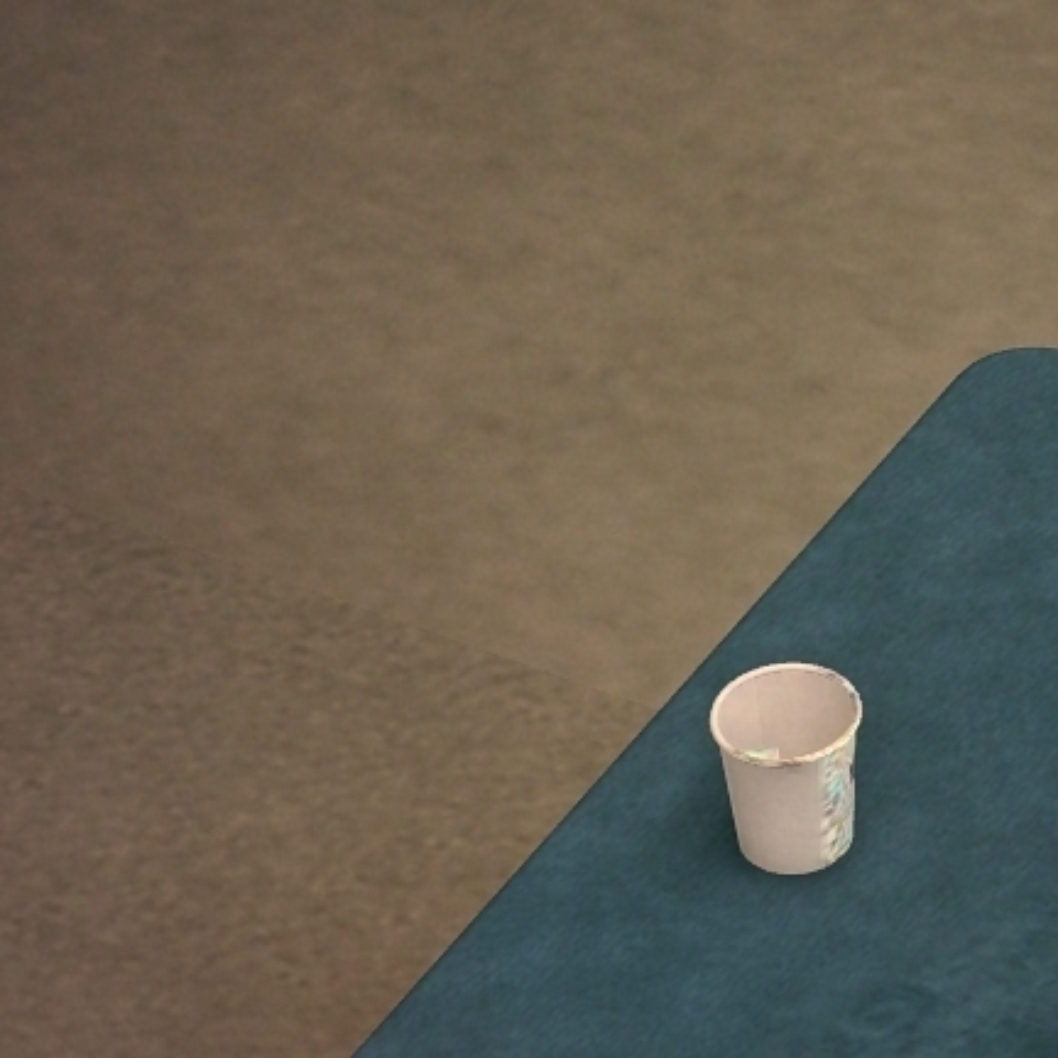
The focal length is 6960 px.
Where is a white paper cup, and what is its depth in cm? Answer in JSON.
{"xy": [811, 789], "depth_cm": 319.8}
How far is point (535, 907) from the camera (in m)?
3.221
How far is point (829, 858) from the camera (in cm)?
323.4
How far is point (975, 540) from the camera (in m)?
3.420
